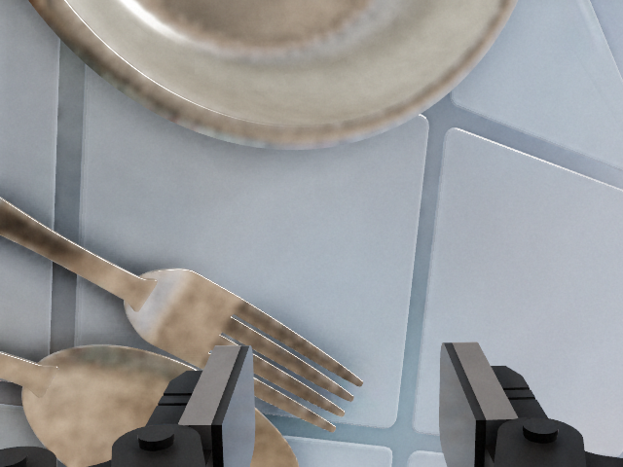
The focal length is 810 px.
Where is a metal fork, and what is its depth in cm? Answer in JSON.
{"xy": [173, 303], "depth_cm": 22.5}
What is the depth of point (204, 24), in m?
0.21
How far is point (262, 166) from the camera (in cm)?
23.1
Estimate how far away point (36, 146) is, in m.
0.20
